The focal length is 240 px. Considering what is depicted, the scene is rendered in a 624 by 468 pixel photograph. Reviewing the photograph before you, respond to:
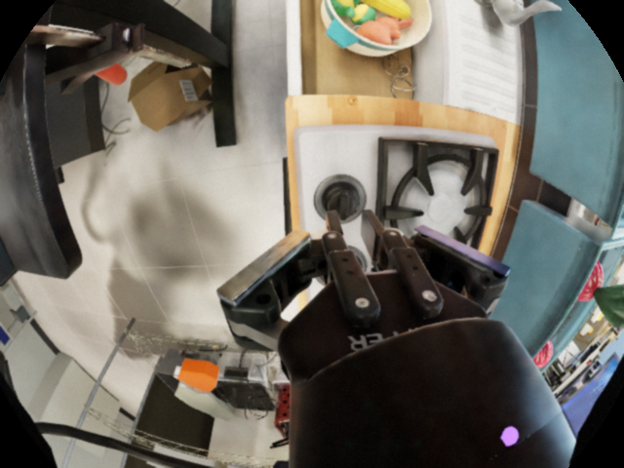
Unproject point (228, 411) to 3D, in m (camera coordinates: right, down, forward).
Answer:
(-0.422, 0.900, 0.924)

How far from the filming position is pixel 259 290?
90 millimetres

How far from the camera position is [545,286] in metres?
0.146

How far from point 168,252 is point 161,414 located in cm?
116.5

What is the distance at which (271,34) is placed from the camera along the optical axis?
564 mm

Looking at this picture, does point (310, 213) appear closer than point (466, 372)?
No

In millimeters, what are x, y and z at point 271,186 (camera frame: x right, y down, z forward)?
(-141, -165, 813)

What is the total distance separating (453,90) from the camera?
0.182m

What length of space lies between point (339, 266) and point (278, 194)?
29.86 inches

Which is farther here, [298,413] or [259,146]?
[259,146]

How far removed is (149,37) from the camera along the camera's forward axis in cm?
23.1

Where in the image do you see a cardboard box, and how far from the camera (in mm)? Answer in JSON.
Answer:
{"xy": [180, 94], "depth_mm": 514}

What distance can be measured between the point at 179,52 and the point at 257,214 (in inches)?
23.86

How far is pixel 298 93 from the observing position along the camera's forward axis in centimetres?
19.9

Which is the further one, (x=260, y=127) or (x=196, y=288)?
(x=196, y=288)

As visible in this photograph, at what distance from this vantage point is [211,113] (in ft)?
2.232

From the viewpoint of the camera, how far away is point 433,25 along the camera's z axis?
17.4cm

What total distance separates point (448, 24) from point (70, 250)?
376 millimetres
